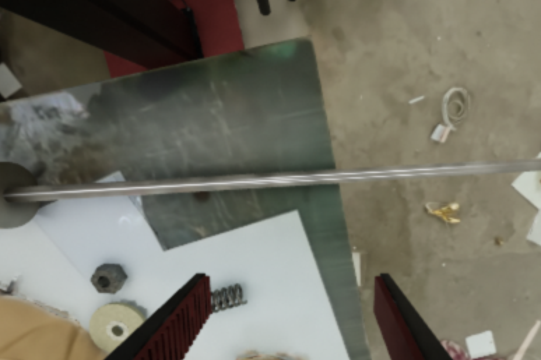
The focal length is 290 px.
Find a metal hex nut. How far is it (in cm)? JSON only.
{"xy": [115, 279], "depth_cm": 31.4}
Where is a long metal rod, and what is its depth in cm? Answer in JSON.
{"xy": [14, 194], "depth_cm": 27.8}
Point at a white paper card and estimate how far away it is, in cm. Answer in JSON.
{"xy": [530, 180], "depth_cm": 106.5}
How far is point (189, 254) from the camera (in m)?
0.324
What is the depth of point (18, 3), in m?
0.485
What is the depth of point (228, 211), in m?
0.317
